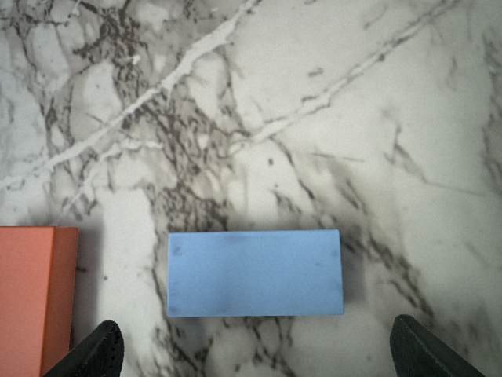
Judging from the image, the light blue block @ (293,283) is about 60 mm long.
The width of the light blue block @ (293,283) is 28 mm.
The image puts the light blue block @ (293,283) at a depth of 105 mm.
